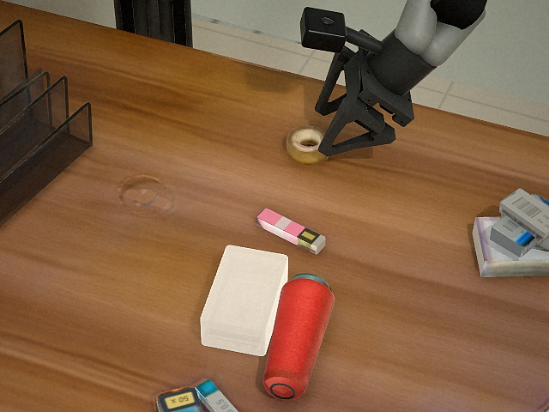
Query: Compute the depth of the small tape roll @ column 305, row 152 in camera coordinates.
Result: 1.37 m
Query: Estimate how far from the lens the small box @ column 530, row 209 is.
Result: 1.24 m
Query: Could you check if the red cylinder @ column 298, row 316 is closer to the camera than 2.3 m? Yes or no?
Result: yes
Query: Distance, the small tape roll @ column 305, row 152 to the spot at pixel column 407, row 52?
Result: 0.16 m
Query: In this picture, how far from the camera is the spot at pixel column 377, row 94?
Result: 1.28 m
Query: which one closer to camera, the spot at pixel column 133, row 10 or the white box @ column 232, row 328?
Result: the white box @ column 232, row 328
